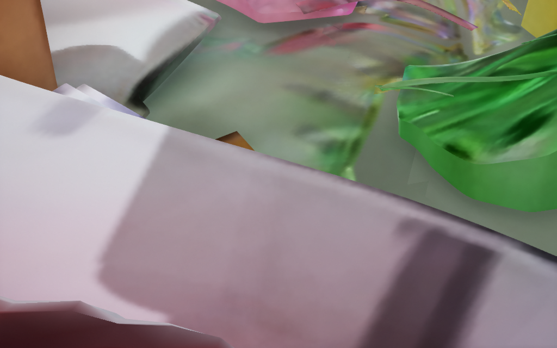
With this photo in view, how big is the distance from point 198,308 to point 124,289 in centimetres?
2.7

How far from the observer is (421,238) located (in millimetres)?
348

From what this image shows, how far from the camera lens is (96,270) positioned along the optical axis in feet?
1.133

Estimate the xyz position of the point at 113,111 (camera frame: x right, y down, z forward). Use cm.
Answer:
(-6.7, -2.5, 41.0)

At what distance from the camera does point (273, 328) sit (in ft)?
1.055

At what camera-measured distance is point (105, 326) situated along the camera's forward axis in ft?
0.797

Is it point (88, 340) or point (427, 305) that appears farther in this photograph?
point (427, 305)

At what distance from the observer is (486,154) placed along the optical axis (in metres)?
0.497

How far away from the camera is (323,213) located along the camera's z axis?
0.359m

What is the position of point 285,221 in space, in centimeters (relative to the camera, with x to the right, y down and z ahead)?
(0.3, 1.7, 35.7)

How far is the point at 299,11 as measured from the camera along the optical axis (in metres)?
0.612

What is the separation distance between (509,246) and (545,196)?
0.164m

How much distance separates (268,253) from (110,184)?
0.233 ft

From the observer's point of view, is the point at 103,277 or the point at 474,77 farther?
the point at 474,77

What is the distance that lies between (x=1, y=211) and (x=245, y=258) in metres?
0.095

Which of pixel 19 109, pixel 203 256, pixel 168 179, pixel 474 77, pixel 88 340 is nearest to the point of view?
pixel 88 340

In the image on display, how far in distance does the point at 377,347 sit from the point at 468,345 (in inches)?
1.10

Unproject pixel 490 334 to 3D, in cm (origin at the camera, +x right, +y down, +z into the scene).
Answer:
(6.6, 5.0, 31.6)

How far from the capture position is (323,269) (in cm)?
33.9

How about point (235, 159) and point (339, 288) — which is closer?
point (339, 288)

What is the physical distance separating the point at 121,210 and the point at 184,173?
0.093 feet

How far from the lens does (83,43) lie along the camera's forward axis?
571mm

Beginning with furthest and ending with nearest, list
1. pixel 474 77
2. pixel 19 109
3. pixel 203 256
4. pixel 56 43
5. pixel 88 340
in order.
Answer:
pixel 56 43
pixel 474 77
pixel 19 109
pixel 203 256
pixel 88 340
